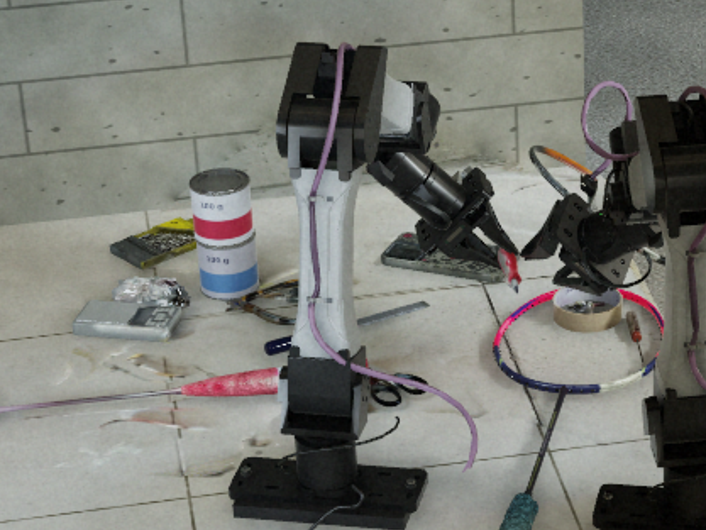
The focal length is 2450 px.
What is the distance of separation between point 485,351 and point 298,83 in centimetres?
52.4

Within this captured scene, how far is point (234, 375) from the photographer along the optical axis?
2778 mm

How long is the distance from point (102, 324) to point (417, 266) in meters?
0.396

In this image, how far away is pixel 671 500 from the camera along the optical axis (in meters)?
2.434

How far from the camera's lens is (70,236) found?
317.8 centimetres

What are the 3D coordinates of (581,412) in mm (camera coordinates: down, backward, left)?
(164, -2715, -253)

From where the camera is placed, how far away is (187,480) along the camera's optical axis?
263.9 cm

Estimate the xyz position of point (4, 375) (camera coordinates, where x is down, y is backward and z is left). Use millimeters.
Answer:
(127, -2865, 402)

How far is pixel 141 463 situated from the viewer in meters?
2.675

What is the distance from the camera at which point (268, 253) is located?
10.178 feet

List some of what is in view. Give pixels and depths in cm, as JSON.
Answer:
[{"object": "drill bit case", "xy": [171, 234], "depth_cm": 314.6}]

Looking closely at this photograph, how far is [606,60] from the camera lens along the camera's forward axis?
4.651 m

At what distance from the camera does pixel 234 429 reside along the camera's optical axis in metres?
2.727

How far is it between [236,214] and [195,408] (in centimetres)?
28.7
